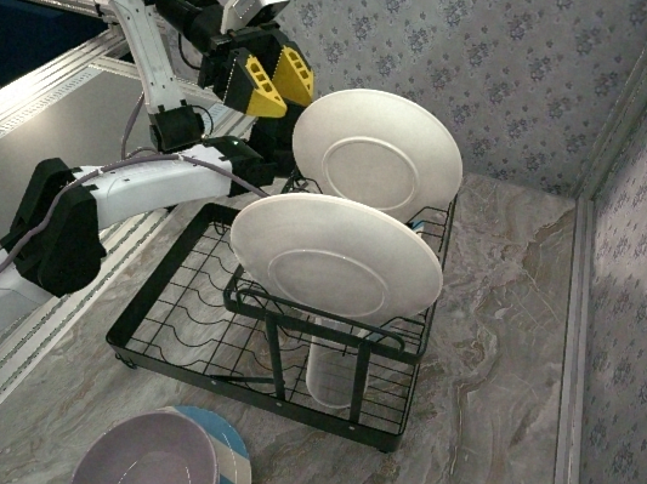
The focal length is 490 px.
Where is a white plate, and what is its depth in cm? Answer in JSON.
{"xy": [396, 132], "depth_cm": 49.6}
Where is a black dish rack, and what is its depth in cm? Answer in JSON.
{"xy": [392, 440], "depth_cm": 58.5}
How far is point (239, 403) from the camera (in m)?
0.662
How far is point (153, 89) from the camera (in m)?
0.812
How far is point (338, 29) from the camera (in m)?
0.983
